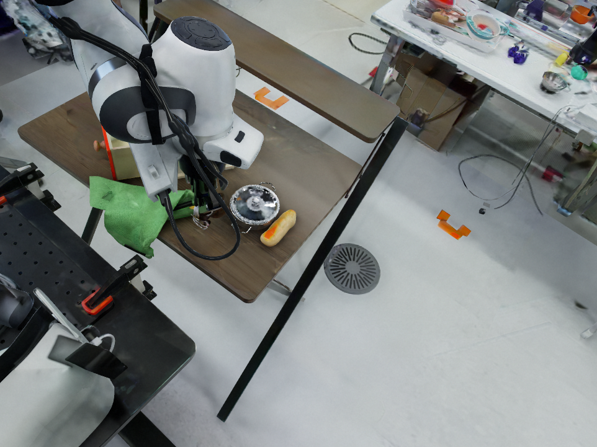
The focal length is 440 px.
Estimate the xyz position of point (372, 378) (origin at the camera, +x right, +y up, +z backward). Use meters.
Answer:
(0.250, -0.526, -1.478)

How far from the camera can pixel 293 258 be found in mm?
1689

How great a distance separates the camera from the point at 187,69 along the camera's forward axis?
0.500 meters

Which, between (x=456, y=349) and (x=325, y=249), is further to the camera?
(x=456, y=349)

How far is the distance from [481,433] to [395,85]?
1787 millimetres

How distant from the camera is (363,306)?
1626 mm

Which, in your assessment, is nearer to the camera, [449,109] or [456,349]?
[456,349]

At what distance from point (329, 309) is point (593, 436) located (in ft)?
3.296

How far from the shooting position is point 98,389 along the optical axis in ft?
1.674

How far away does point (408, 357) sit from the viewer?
154.4cm

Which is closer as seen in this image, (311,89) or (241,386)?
(311,89)

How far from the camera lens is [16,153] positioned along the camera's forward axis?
68.24 inches

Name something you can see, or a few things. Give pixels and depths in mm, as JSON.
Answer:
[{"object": "silver pot lid", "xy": [244, 203], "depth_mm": 878}, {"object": "green cloth", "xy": [143, 225], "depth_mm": 829}, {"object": "yellow bread roll", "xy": [275, 229], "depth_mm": 863}]

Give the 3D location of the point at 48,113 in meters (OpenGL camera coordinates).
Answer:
(-0.550, 0.241, -0.962)

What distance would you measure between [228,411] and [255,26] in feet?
3.514

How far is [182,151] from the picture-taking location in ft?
2.041

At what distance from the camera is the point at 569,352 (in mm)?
1673

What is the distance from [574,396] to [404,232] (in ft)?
2.805
